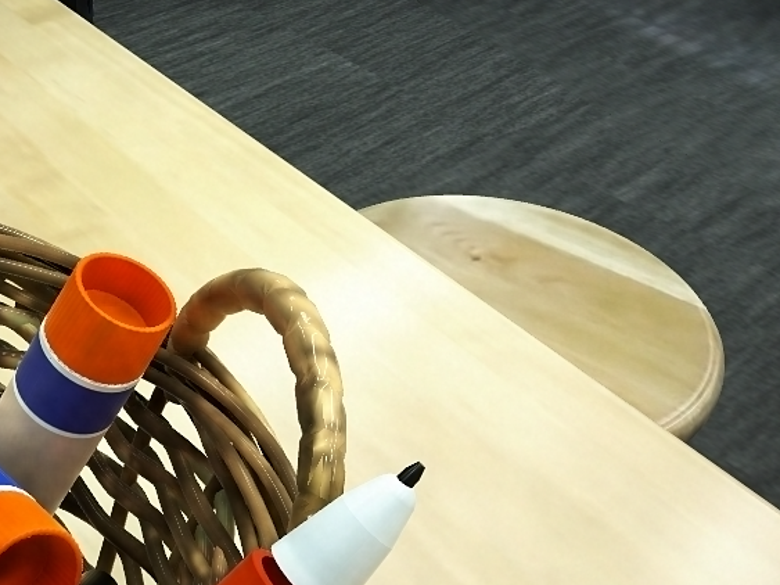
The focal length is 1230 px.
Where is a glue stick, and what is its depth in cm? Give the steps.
Position in the image: (108, 327)
Endpoints: (27, 348), (123, 405)
Size in pixels = √((123 − 27)² + (405 − 348)²) = 112 px
Actual size ≈ 1.7 cm
Distance = focal length × actual size / size in pixels = 1230 × 1.7 / 112 = 18.7 cm
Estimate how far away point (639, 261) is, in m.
1.002
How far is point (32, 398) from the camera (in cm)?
18.8
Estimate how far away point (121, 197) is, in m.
0.453
